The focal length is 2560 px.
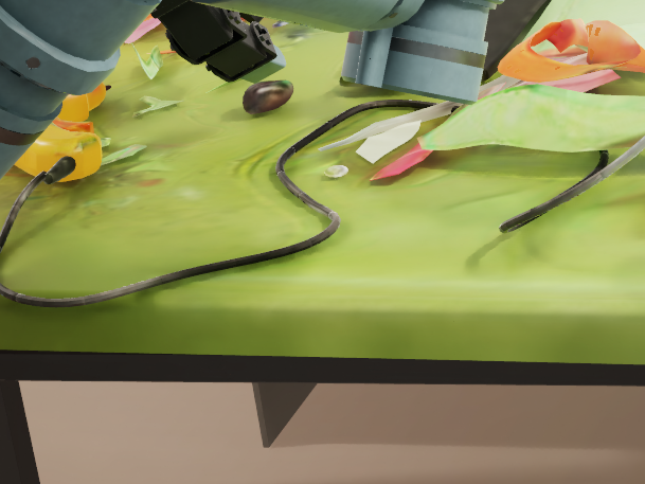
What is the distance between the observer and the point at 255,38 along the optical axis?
4.383 feet

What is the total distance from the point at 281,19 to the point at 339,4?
2.5cm

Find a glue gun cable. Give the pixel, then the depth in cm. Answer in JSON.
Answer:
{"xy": [42, 301], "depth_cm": 119.3}

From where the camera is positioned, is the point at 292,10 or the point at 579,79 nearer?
the point at 292,10

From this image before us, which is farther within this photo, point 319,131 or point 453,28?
point 319,131

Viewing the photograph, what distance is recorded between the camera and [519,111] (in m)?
1.279

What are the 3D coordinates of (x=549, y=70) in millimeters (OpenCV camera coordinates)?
(113, -85, 1272)

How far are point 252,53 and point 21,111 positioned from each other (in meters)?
0.388

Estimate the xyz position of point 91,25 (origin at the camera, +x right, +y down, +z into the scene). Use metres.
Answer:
(-0.084, -0.079, 0.939)

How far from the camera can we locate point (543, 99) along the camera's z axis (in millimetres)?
1280

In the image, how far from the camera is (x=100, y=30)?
0.943 meters

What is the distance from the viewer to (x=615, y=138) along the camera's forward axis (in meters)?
1.247

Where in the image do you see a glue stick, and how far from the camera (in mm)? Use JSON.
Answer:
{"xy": [382, 125], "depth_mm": 1356}

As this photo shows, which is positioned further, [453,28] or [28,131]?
[453,28]

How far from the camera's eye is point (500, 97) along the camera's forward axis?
1.290m

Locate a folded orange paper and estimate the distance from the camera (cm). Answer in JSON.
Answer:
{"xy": [604, 35], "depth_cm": 126.3}

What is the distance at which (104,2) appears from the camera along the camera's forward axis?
934mm

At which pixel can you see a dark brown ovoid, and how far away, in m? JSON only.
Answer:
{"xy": [266, 91], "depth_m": 1.406}

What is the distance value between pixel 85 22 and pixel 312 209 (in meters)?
0.342

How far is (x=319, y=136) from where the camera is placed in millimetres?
1363

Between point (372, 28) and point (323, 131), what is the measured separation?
0.269 metres
